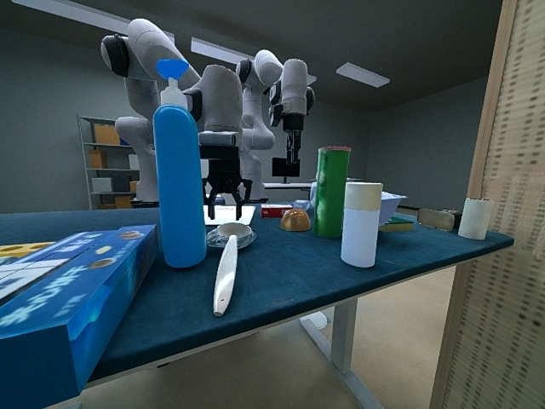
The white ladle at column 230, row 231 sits 39 cm from the camera.
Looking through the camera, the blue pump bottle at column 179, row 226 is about 26 cm away.
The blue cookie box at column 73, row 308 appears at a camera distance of 12 cm.
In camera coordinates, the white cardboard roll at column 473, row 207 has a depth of 43 cm.
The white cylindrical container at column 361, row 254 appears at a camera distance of 28 cm.
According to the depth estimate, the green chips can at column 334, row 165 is 40 cm from the camera.
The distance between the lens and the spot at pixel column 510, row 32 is 48 cm.
